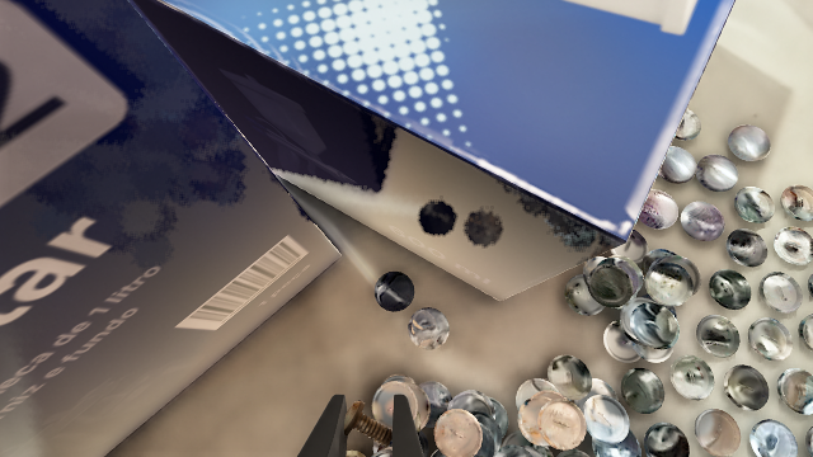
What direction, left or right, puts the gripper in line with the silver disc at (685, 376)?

Right.

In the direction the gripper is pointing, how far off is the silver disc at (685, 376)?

Approximately 5.7 centimeters.

